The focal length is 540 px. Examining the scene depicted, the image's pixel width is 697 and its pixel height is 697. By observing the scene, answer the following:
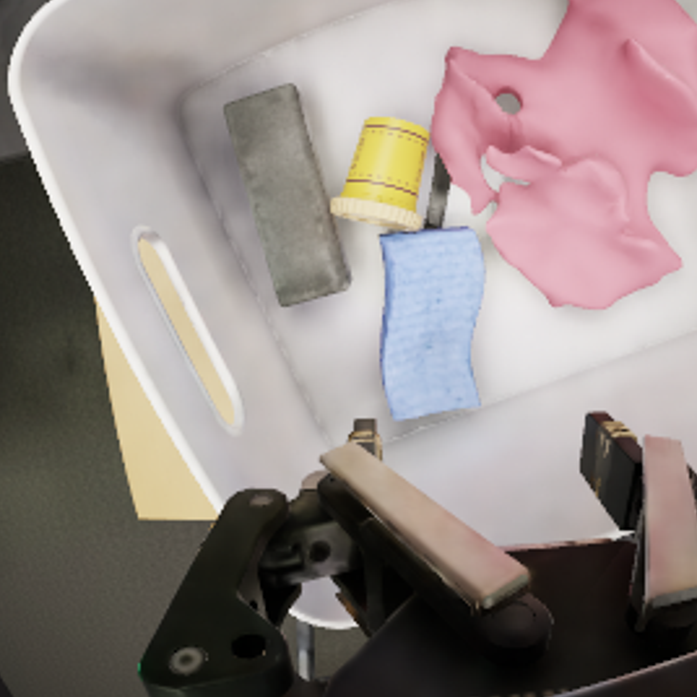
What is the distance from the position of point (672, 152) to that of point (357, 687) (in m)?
0.340

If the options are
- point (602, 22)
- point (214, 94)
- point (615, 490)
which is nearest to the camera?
point (615, 490)

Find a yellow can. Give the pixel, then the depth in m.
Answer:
[401, 165], 0.277 m

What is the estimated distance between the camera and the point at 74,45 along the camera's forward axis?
0.187 m

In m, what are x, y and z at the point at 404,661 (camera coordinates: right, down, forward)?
(0.008, 0.045, 0.069)

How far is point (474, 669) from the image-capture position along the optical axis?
0.065 m

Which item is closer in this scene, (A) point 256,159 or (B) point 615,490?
(B) point 615,490

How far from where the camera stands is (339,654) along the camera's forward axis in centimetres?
165.6

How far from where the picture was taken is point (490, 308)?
335 mm

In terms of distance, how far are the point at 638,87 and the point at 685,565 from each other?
0.929 ft

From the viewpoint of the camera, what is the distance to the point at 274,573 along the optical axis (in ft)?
0.371

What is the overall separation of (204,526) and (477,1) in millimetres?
1539

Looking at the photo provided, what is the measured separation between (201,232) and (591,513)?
24.6 cm

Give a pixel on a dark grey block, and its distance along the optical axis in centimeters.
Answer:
[282, 146], 28.8 centimeters

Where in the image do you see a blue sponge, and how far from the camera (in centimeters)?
[446,321], 31.6 centimeters

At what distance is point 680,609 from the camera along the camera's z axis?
6.3cm

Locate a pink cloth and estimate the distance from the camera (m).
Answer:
[583,230], 0.290 m

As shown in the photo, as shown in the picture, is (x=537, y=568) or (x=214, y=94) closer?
(x=537, y=568)

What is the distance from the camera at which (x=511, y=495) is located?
0.255m

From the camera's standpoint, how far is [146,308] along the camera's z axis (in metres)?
0.210

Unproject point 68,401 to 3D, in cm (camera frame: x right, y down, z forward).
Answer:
(-81.7, 12.0, 144.1)
